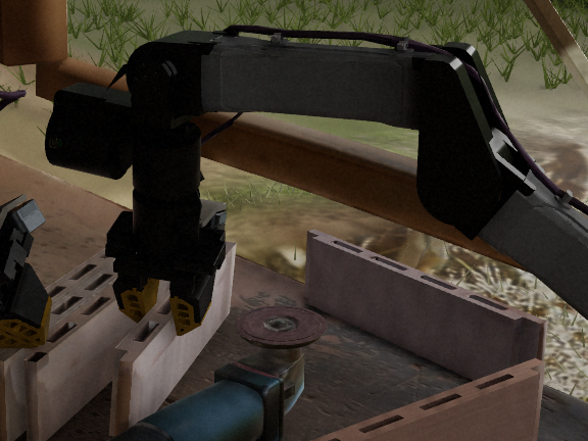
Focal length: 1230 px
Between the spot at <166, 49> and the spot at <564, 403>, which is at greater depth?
the spot at <564, 403>
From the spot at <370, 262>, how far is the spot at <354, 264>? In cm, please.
2.5 cm
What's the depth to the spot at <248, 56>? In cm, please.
95.2 cm
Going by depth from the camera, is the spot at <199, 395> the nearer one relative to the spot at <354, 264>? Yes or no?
yes
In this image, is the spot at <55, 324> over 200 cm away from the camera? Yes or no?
no
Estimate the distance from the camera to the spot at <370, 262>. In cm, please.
130.7 cm
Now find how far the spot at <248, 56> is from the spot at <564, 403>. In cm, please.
47.9 cm
